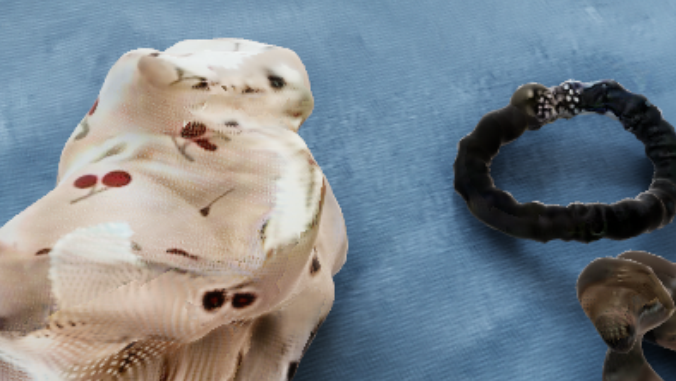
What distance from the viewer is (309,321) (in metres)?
0.165

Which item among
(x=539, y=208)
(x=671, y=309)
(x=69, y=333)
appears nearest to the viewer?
(x=69, y=333)

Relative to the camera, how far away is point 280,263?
0.436 feet

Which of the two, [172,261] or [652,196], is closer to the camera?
[172,261]

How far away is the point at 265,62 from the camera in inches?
6.19

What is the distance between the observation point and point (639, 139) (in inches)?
8.74

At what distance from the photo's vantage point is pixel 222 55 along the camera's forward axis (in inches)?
5.89

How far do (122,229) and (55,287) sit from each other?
0.014 meters

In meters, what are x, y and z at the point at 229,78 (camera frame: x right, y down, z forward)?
(-0.019, -0.019, 0.144)

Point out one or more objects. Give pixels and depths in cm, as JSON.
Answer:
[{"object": "cream spotted scrunchie", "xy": [189, 157], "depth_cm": 13.7}, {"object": "black hair tie", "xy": [645, 213], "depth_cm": 19.8}]

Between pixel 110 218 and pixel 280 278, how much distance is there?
2.8cm

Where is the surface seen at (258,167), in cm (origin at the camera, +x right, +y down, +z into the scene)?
(-1.3, -0.4, 13.7)

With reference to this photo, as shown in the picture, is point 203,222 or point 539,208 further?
point 539,208

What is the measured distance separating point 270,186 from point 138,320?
0.029m

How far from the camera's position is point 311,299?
161 millimetres

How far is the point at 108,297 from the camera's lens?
12.2cm

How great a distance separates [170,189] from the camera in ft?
0.448

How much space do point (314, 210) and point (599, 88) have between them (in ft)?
0.354
